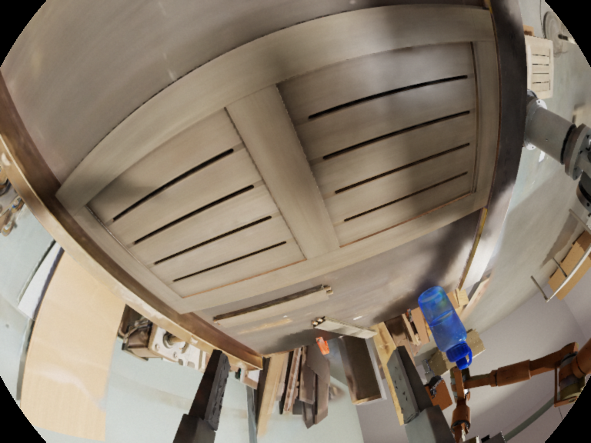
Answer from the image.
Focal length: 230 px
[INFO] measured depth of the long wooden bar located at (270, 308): 19.6 in
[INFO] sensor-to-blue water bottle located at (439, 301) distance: 21.2 in
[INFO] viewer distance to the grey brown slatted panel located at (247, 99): 9.0 in
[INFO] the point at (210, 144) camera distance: 10.2 in
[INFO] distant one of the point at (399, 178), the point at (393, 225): The point at (393, 225)
